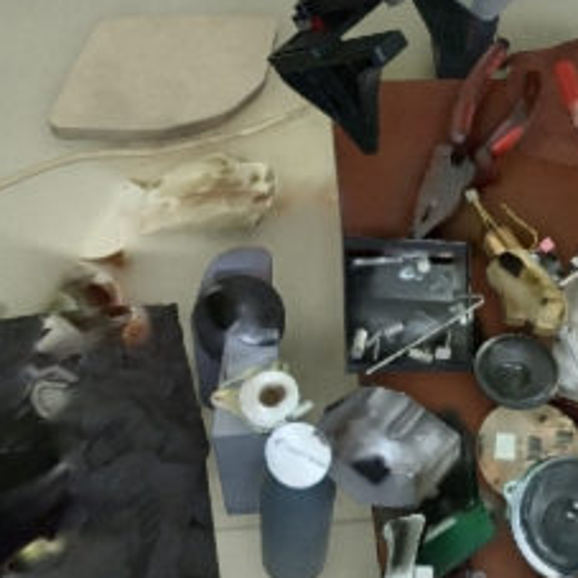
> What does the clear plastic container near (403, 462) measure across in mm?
86 mm
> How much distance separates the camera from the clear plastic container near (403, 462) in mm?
690 mm
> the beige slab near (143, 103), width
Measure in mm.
199 mm
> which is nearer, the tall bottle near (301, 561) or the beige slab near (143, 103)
the tall bottle
